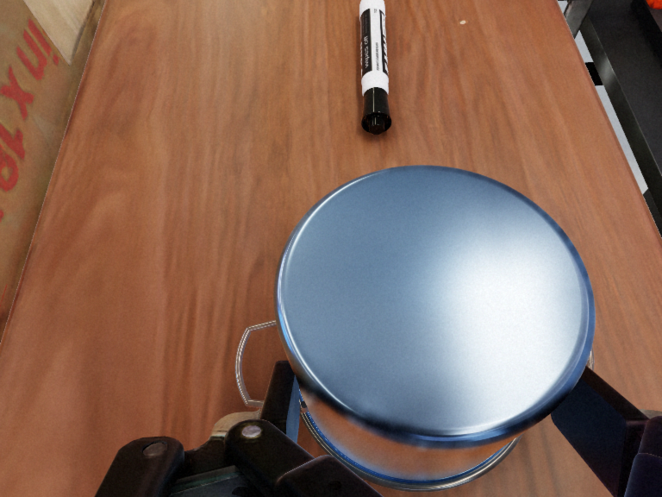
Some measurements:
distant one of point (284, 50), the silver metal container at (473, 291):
Point (284, 50)
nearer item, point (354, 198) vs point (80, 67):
Point (354, 198)
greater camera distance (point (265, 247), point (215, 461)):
Point (265, 247)
